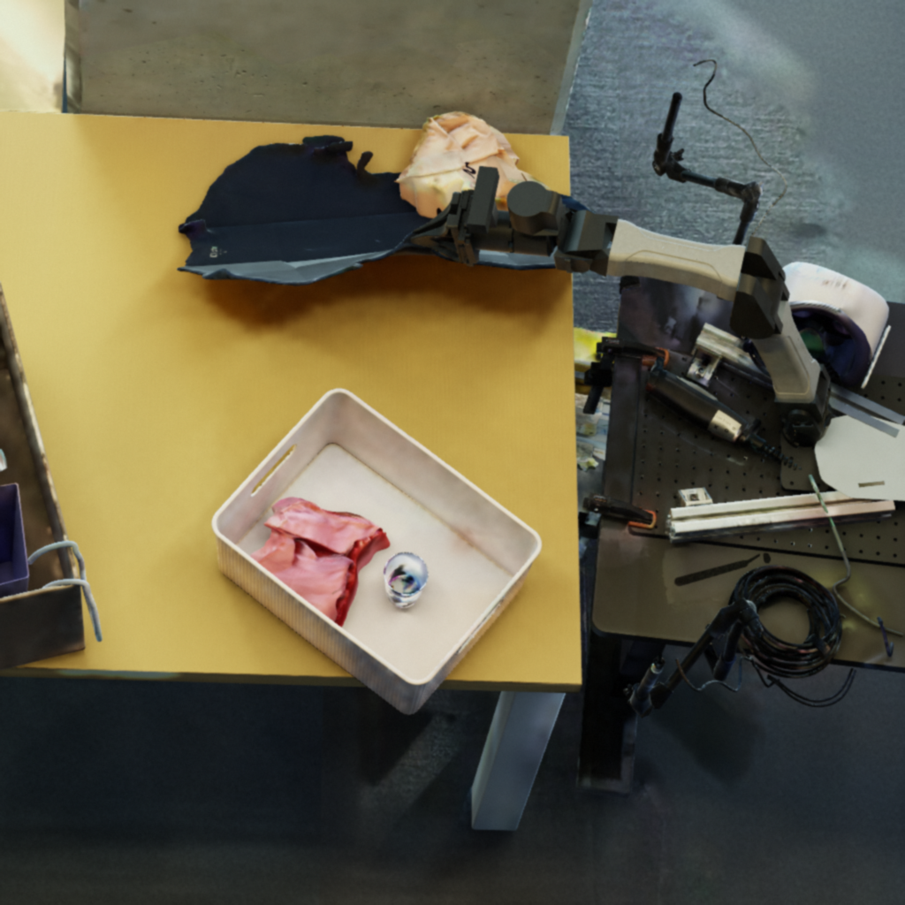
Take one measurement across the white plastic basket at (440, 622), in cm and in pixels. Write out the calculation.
Physical size ≈ 39.4 cm
Edge pixels: (261, 462), (483, 634)
Size in the image = sqrt((483 - 261)^2 + (634 - 462)^2) = 281 px
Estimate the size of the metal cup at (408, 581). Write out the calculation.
Physical size ≈ 6.3 cm
Edge pixels: (383, 569), (423, 589)
Size in the image = sqrt((423 - 383)^2 + (589 - 569)^2) = 45 px
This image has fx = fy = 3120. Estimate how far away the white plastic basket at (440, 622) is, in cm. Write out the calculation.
Depth = focal length * physical size / size in the image = 3120 * 39.4 / 281 = 437.5 cm
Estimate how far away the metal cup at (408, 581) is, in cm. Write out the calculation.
Depth = focal length * physical size / size in the image = 3120 * 6.3 / 45 = 436.8 cm
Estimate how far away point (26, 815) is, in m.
5.058
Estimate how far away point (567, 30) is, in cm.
457.6
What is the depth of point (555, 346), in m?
4.678
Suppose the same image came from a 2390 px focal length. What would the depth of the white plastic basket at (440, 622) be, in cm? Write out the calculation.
Depth = focal length * physical size / size in the image = 2390 * 39.4 / 281 = 335.1 cm
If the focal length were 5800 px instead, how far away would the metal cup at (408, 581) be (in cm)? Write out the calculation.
Depth = focal length * physical size / size in the image = 5800 * 6.3 / 45 = 812.0 cm
